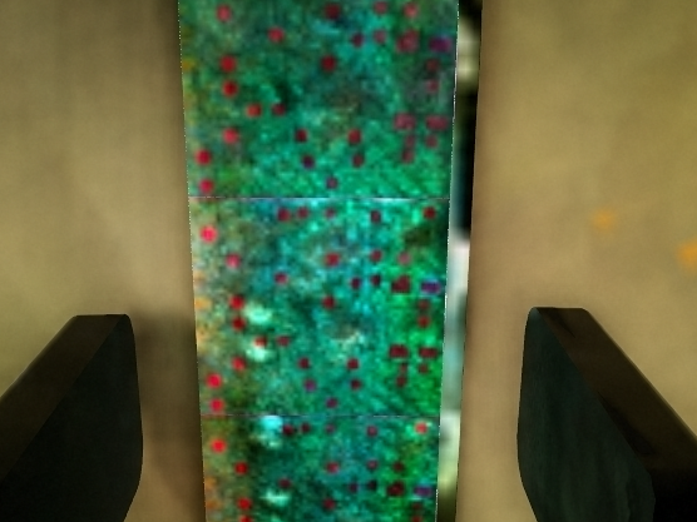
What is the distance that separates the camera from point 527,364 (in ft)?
0.298

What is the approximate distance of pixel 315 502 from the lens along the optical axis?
0.343 feet

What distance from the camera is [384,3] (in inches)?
3.41

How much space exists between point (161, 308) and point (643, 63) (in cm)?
6.6

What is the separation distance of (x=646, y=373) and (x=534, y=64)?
0.141 ft

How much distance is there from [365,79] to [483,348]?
3.8cm

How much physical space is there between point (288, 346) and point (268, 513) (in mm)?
24

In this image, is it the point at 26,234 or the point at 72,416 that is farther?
the point at 26,234

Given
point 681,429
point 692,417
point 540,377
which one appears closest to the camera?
point 681,429

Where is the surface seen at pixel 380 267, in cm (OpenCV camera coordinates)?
(0.4, 0.1, 9.5)

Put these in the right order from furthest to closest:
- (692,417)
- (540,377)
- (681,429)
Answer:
(692,417) > (540,377) > (681,429)

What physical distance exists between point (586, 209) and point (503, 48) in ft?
0.073

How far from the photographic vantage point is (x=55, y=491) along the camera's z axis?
0.066m

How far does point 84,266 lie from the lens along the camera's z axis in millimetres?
99

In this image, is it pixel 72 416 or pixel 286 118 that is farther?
pixel 286 118

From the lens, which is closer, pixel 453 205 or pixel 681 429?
pixel 681 429

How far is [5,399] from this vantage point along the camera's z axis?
6.7cm

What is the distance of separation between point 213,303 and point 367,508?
1.37 inches

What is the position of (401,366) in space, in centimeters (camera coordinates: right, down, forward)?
(0.7, 1.3, 9.9)

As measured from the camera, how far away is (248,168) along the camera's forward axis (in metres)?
0.092

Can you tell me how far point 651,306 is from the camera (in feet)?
0.331

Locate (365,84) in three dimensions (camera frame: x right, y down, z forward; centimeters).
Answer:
(0.2, -2.0, 8.9)

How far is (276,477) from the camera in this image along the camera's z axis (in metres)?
0.103
